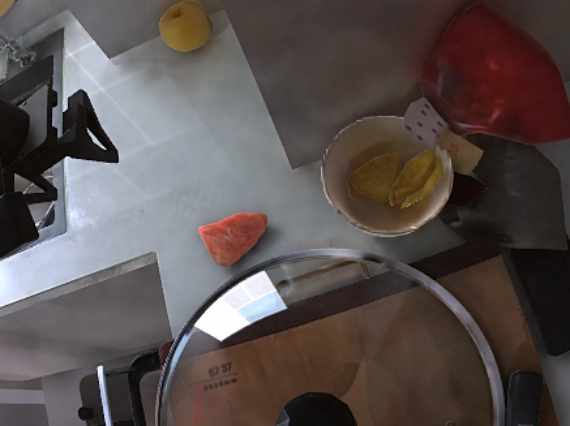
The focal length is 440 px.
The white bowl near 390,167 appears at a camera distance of 455 mm.
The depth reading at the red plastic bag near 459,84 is 364 mm.
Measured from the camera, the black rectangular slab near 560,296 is 403 mm away.
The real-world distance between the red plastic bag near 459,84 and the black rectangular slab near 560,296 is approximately 246 mm.
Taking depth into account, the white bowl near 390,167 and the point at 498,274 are 158 mm apart.
